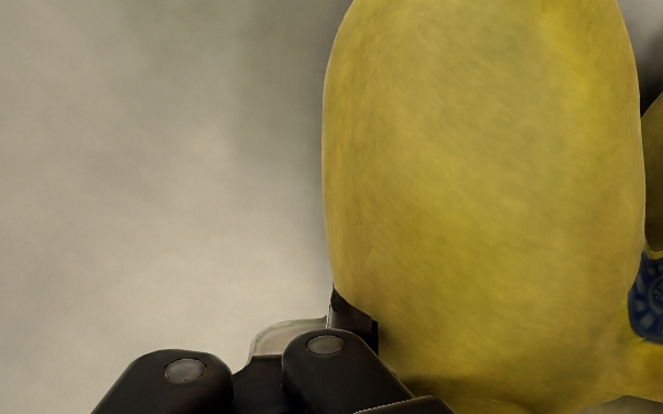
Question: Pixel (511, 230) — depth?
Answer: It's about 118 mm away.

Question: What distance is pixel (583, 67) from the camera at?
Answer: I'd say 118 mm.

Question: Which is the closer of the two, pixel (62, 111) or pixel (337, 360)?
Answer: Pixel (337, 360) sits closer.

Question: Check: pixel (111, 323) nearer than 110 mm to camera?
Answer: No

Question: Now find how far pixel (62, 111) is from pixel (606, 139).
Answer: 103 mm

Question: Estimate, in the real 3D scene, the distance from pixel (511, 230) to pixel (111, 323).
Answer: Around 102 mm, point to point.

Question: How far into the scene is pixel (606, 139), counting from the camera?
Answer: Around 121 mm.

